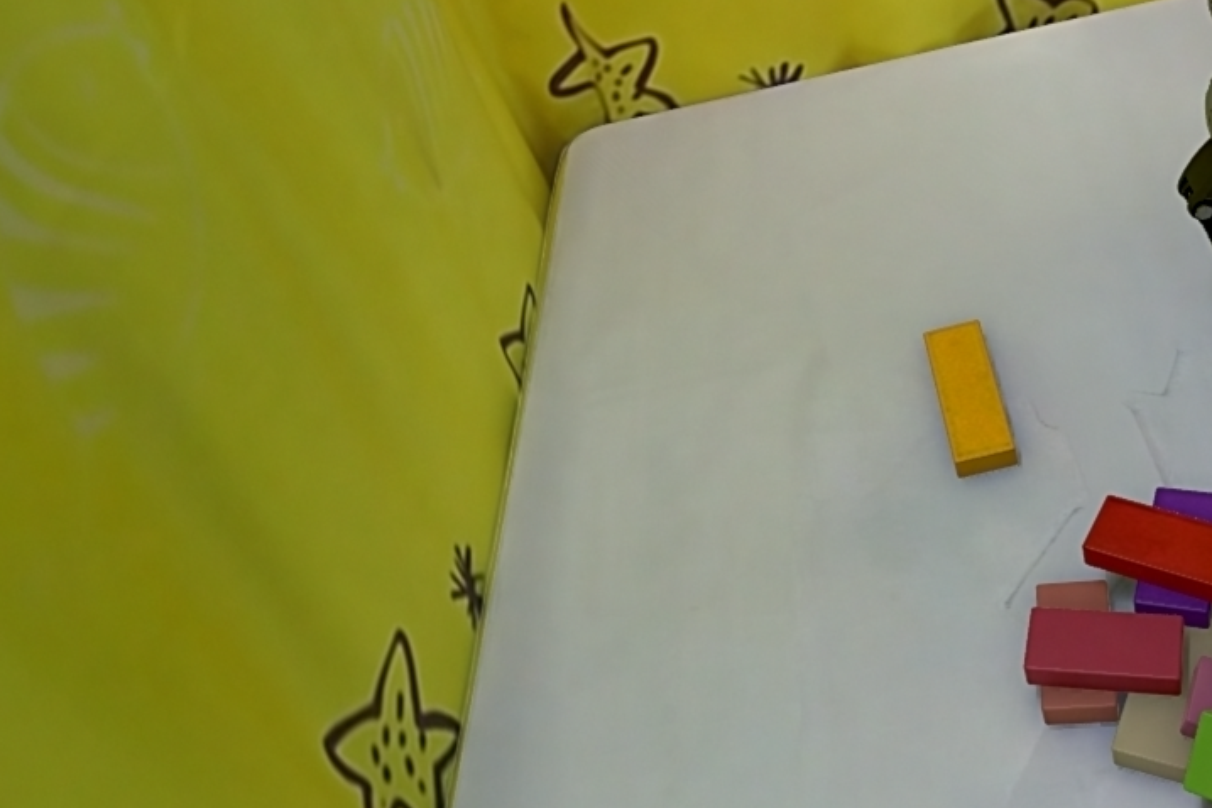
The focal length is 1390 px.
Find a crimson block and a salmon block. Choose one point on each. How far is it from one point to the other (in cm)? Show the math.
Crimson block: at (1060, 649), depth ~ 54.5 cm
Salmon block: at (1089, 704), depth ~ 54.0 cm
Difference across the image ~ 2.3 cm
Depth difference = 54.5 - 54.0 = 0.5 cm
Total distance = sqrt(difference across the image**2 + depth difference**2) = sqrt(2.3**2 + 0.5**2) = 2.4 cm
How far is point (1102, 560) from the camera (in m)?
0.56
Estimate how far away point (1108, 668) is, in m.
0.53
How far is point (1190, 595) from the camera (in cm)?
54.7
